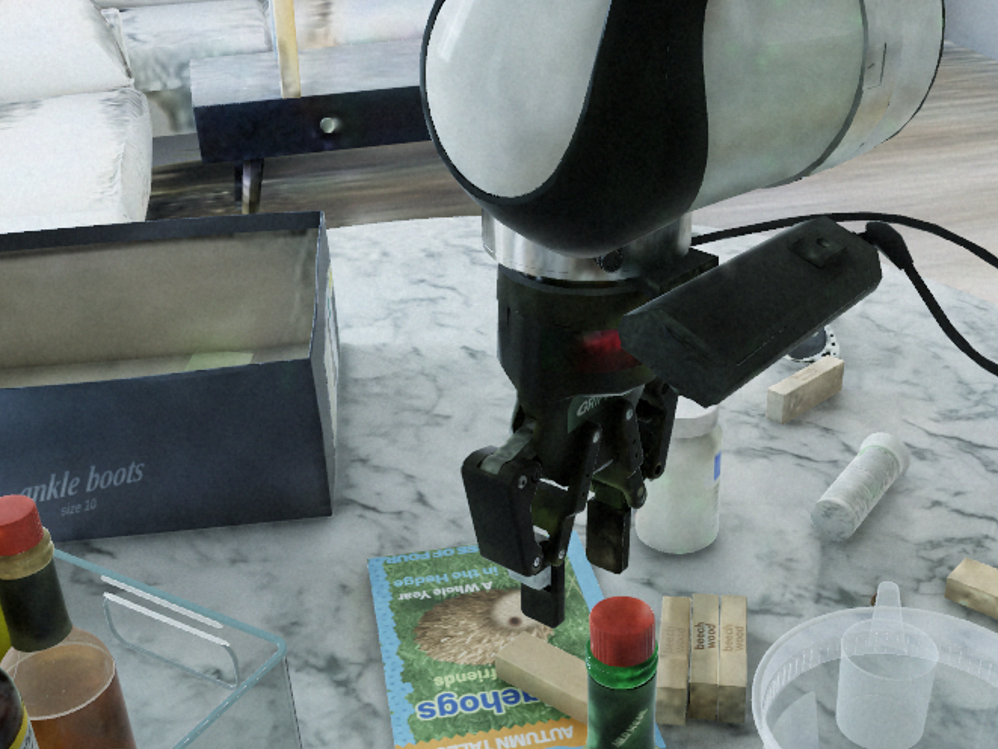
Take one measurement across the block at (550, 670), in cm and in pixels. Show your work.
True span: about 2.9 cm
Edge pixels: (536, 697), (562, 649)
Span in pixels = sqrt((562 - 536)^2 + (697 - 649)^2) = 55 px
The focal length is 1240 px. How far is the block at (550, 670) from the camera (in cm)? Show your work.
Depth = focal length * true span / span in pixels = 1240 * 2.9 / 55 = 65.4 cm
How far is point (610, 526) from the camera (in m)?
0.612
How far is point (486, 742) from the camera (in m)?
0.621
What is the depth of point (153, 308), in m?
1.011
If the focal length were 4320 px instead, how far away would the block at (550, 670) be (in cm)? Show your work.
Depth = focal length * true span / span in pixels = 4320 * 2.9 / 55 = 227.8 cm
